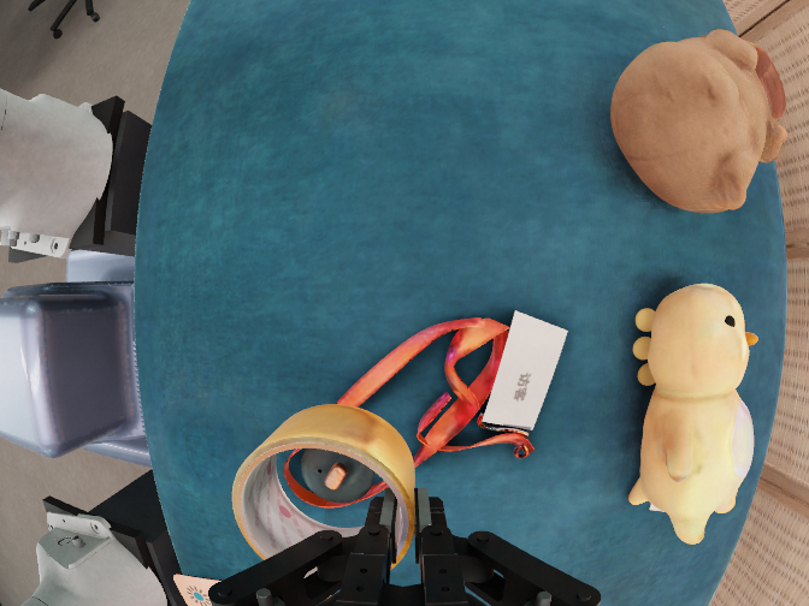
Figure out the distance from the fingertips to the yellow plush toy at (698, 411). Answer in inches. Format: JSON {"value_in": 8.4}
How far from the tips of my gripper is the orange lanyard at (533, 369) (inches)? Format: JSON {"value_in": 6.1}
